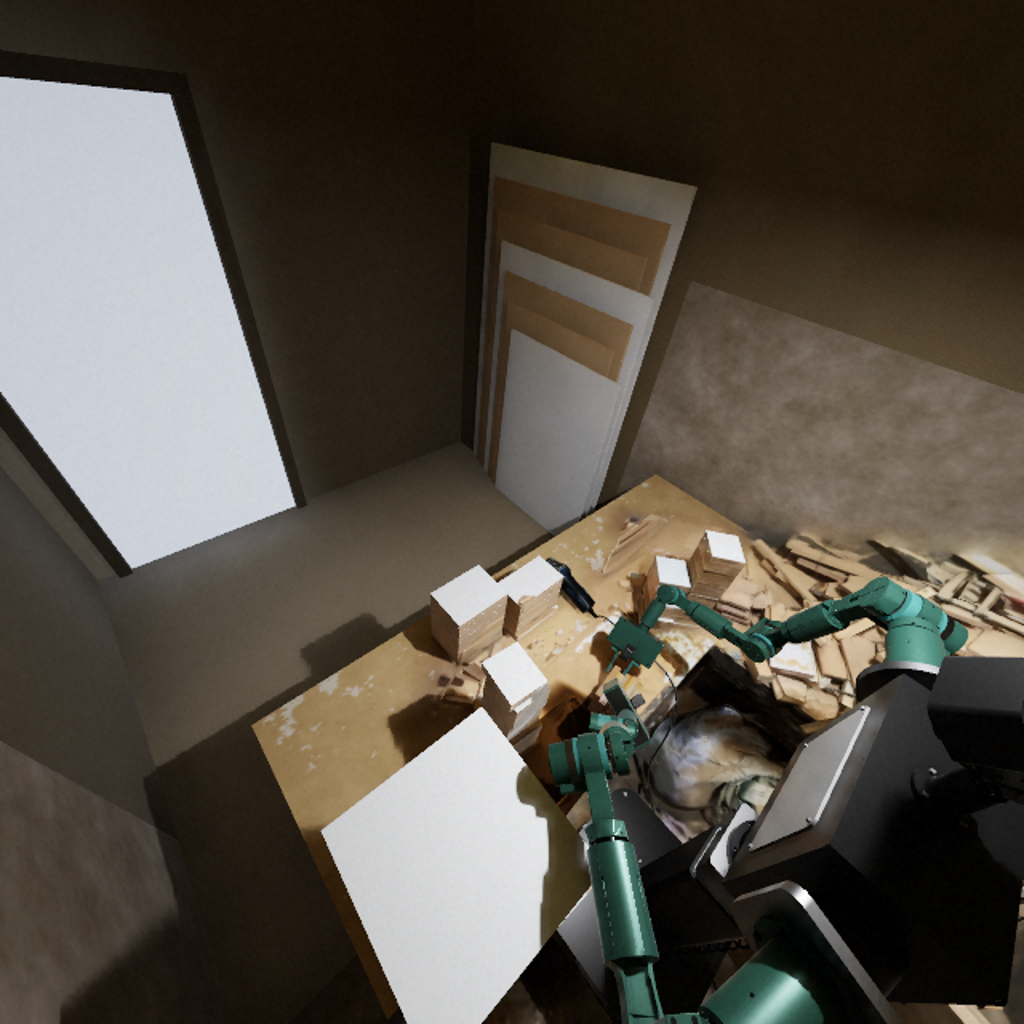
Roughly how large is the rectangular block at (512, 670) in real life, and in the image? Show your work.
Physical size ≈ 12.3 cm
Opposite edges: (499, 651), (529, 695)
Size in the image = √((529 − 499)² + (695 − 651)²) = 53 px
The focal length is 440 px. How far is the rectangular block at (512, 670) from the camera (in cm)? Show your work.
Distance from the camera = focal length × physical size / size in the image = 440 × 12.3 / 53 = 102.1 cm
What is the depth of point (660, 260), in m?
1.85
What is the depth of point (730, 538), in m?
1.44
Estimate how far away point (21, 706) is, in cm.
111.2
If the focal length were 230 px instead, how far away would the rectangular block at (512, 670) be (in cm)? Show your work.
Distance from the camera = focal length × physical size / size in the image = 230 × 12.3 / 53 = 53.4 cm
